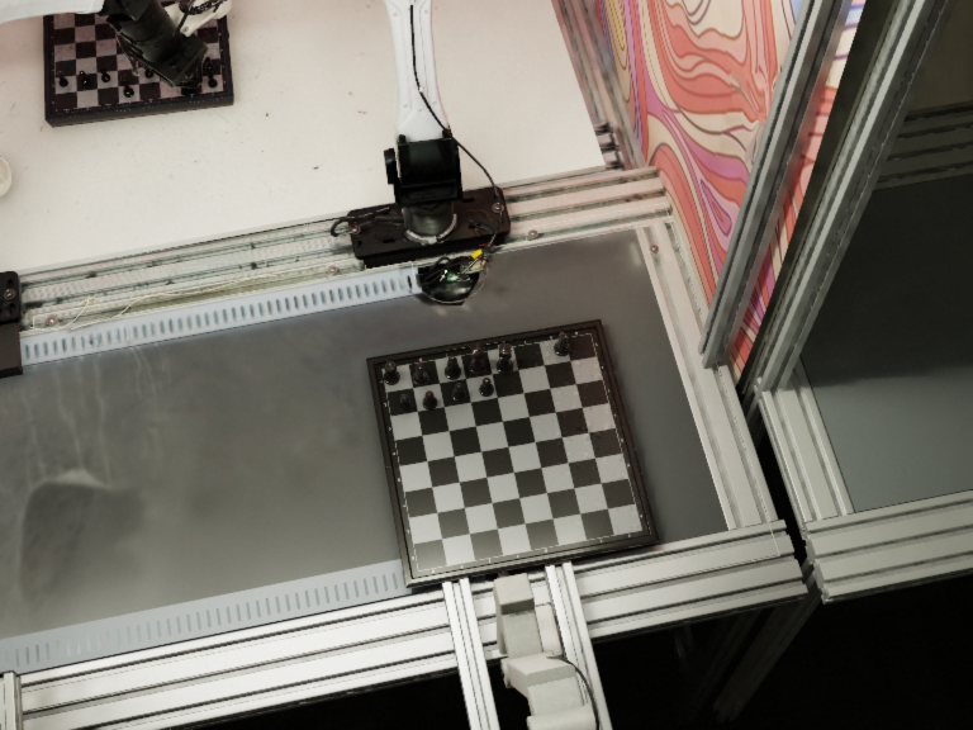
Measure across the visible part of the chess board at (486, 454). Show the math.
Physical span ~ 28.8 cm
Edge pixels: (386, 473), (630, 429)
Span in pixels = sqrt((630 - 386)**2 + (473 - 429)**2) = 248 px
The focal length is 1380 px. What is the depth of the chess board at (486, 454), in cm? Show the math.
Depth = focal length * physical span / span in pixels = 1380 * 28.8 / 248 = 160.3 cm
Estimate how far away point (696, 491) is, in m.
1.599
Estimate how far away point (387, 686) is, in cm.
151.3
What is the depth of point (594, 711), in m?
1.125
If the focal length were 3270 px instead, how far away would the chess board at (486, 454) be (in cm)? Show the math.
Depth = focal length * physical span / span in pixels = 3270 * 28.8 / 248 = 379.7 cm
